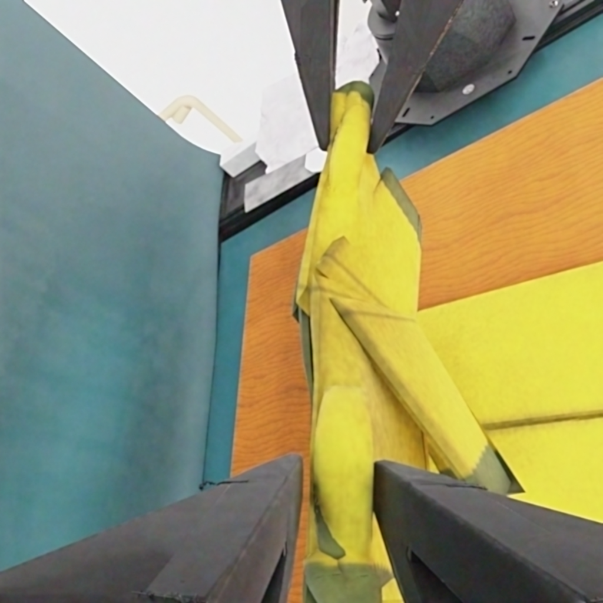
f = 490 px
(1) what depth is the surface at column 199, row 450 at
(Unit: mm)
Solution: Around 550 mm.
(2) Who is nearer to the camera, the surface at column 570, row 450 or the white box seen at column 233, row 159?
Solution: The closer one is the surface at column 570, row 450.
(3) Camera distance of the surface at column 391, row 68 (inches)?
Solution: About 6.1 in from the camera.
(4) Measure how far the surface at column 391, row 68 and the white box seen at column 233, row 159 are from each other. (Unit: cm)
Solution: Roughly 65.8 cm in a straight line.
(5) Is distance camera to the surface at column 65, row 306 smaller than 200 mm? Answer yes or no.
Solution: no
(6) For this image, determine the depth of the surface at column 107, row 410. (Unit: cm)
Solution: 51.1 cm from the camera.
